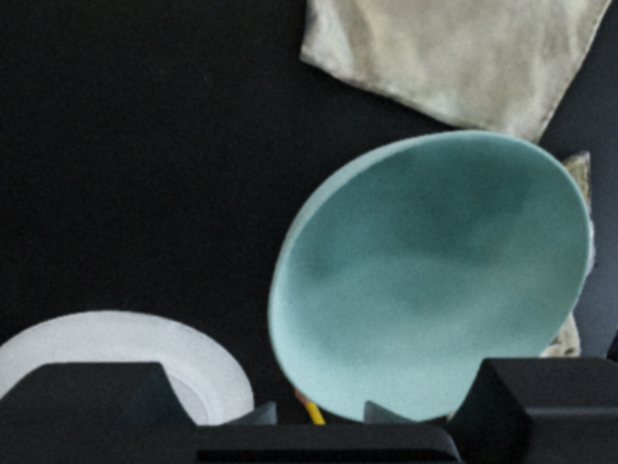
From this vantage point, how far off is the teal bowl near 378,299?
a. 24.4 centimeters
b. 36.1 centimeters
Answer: a
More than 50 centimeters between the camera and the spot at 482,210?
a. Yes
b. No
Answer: b
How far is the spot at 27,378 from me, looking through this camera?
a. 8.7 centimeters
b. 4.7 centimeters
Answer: b
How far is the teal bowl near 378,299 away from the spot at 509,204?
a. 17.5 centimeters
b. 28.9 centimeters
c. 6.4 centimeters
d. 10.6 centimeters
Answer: d
